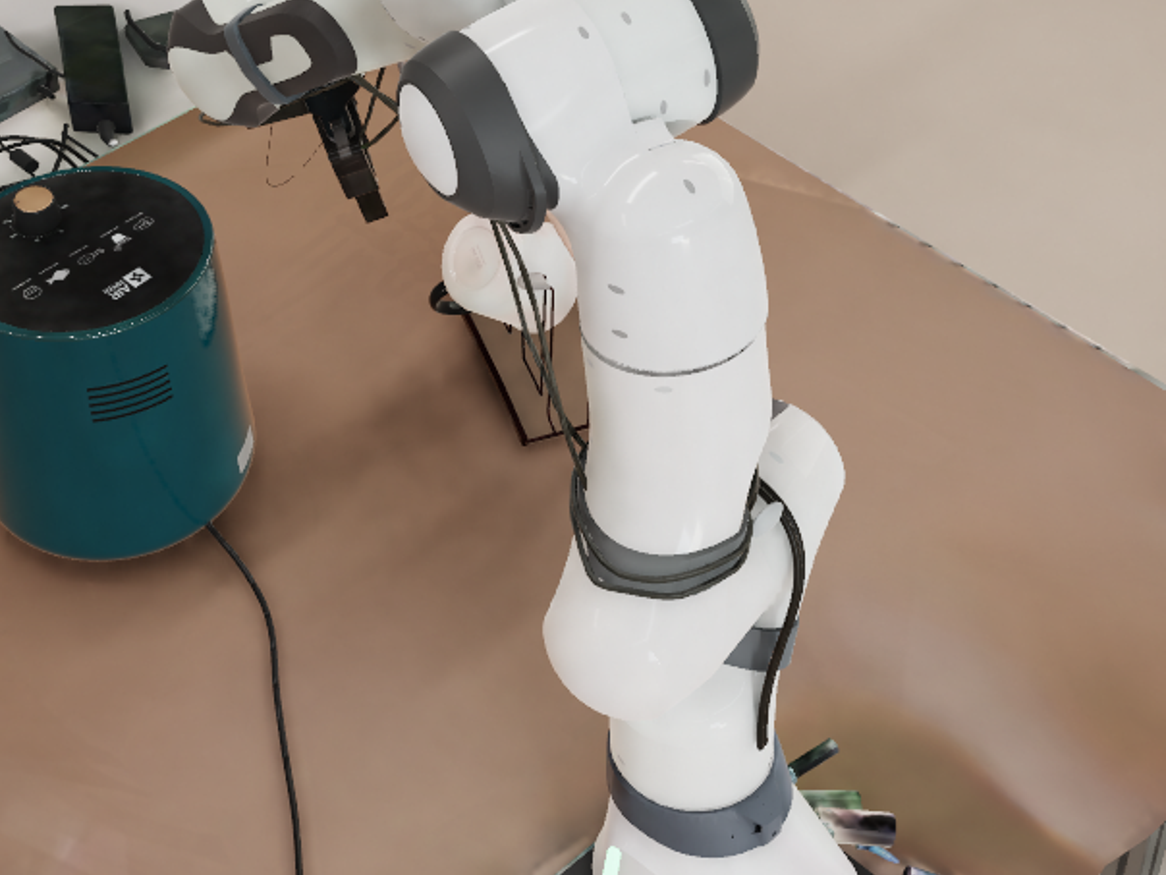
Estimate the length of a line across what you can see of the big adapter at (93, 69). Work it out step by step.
True size ≈ 6.2 cm
Opposite edges: (63, 74), (123, 65)
Apparent size = √((123 − 63)² + (74 − 65)²) = 61 px
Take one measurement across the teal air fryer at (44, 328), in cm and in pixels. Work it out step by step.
True size ≈ 31.6 cm
Opposite edges: (14, 185), (95, 561)
Apparent size = √((95 − 14)² + (561 − 185)²) = 385 px
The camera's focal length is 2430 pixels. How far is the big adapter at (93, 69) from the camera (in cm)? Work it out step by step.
Distance = focal length × true size / apparent size = 2430 × 6.2 / 61 = 247.0 cm
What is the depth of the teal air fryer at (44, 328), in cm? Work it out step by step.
Distance = focal length × true size / apparent size = 2430 × 31.6 / 385 = 199.4 cm
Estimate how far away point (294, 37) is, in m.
1.565
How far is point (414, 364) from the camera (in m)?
2.197
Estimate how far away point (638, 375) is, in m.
1.387
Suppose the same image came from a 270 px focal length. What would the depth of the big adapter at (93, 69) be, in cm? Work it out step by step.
Distance = focal length × true size / apparent size = 270 × 6.2 / 61 = 27.4 cm
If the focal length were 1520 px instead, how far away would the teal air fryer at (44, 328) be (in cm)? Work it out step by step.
Distance = focal length × true size / apparent size = 1520 × 31.6 / 385 = 124.8 cm
